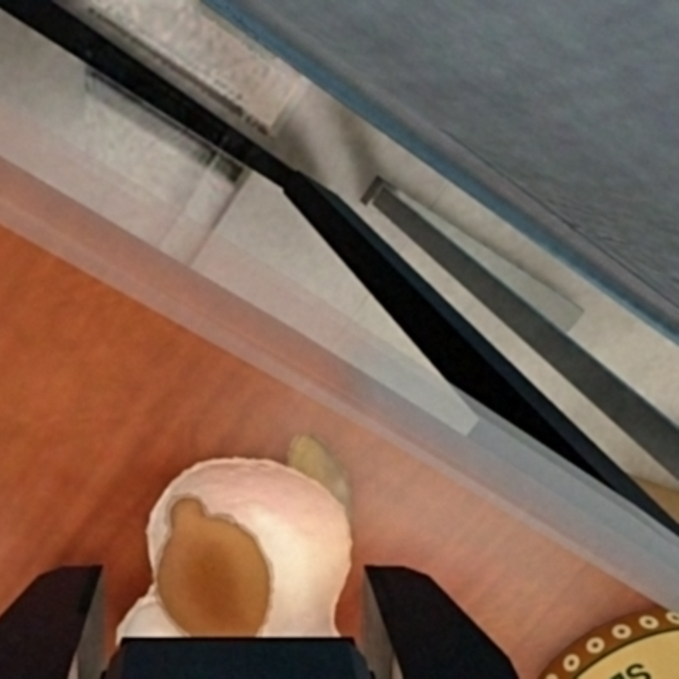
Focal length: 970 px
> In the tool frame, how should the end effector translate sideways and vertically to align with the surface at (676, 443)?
The alignment correction needed for the surface at (676, 443) in gripper coordinates is 23.1 centimetres to the right and 8.1 centimetres down.
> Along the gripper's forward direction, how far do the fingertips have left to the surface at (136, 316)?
I'd say 1.1 centimetres.
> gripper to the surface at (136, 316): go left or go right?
The surface at (136, 316)? left.
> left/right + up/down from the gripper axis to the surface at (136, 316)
Go 1.8 centimetres to the left and 5.5 centimetres up.
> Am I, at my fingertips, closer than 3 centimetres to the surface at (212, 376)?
no
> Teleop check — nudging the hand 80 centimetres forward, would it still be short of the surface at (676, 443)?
no
